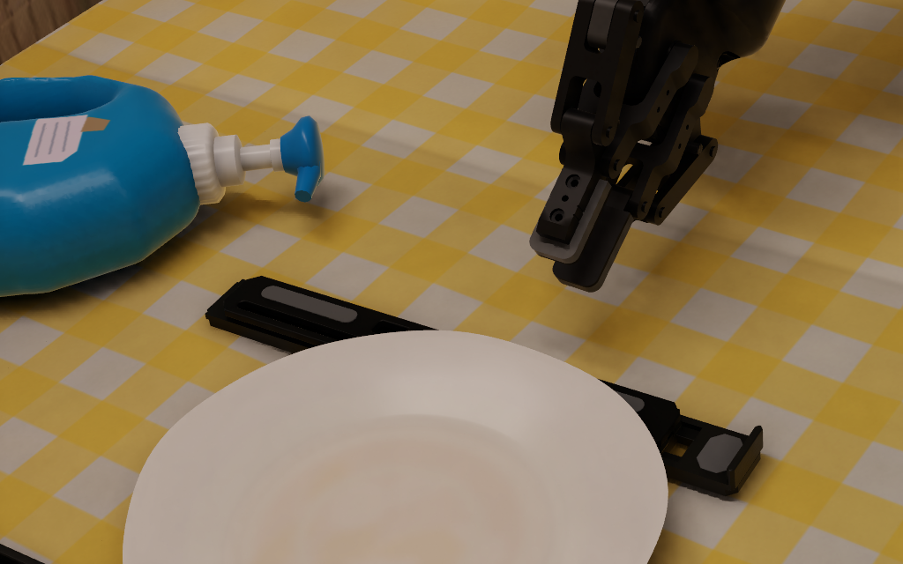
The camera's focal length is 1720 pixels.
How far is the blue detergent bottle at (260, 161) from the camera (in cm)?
83.4
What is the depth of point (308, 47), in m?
1.001
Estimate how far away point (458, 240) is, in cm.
82.9
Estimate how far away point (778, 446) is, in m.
0.692
